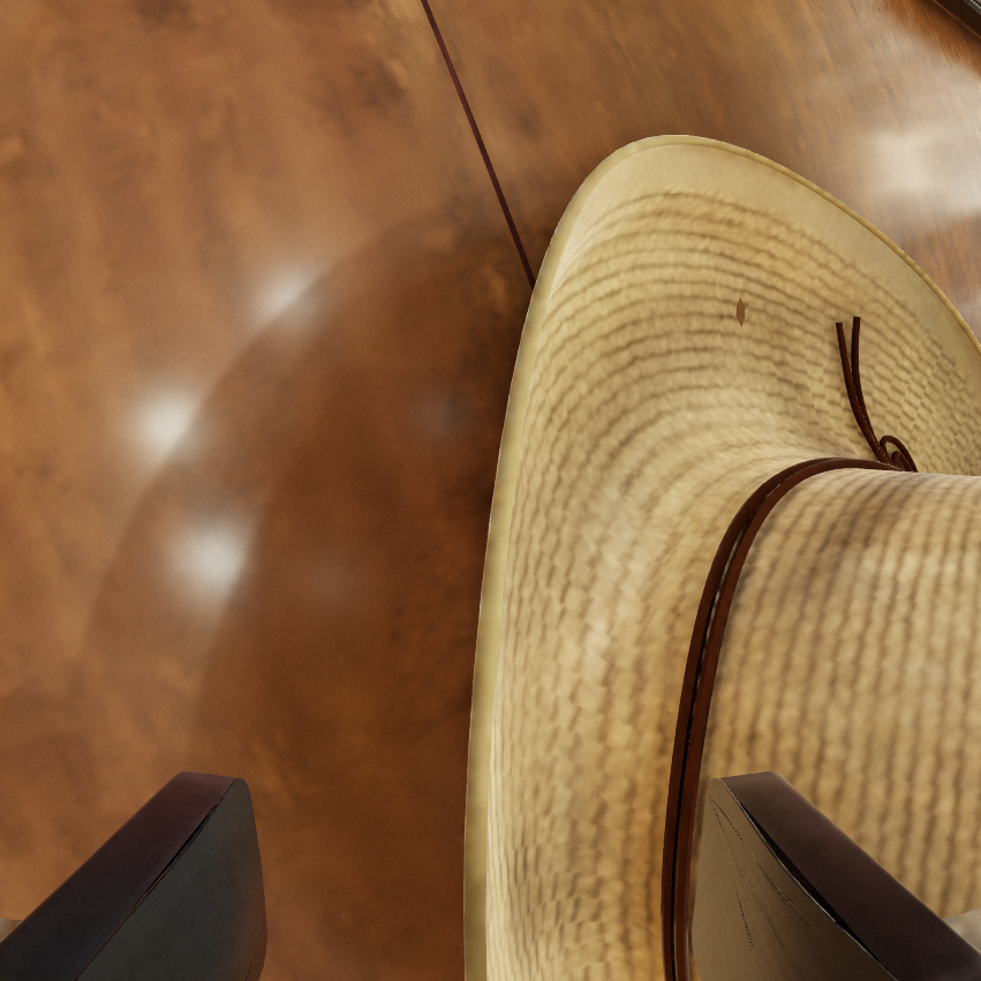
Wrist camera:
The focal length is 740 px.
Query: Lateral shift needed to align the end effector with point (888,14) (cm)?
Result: 18.3 cm right
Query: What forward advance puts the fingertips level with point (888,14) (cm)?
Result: 17.6 cm
